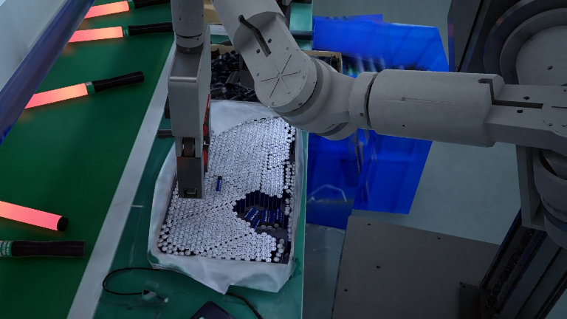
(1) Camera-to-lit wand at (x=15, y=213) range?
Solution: 1.05 meters.
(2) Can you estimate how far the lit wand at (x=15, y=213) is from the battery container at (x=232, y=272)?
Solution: The distance is about 0.43 meters.
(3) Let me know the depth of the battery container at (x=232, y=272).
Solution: 0.97 meters or so.
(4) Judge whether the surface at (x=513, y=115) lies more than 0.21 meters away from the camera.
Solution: Yep.
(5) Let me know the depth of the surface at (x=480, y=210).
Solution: The depth is 2.23 meters.
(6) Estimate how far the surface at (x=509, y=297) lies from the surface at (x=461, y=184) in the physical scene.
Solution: Best guess: 1.17 meters.
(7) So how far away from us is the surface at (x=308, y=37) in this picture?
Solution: Estimated at 1.61 meters.
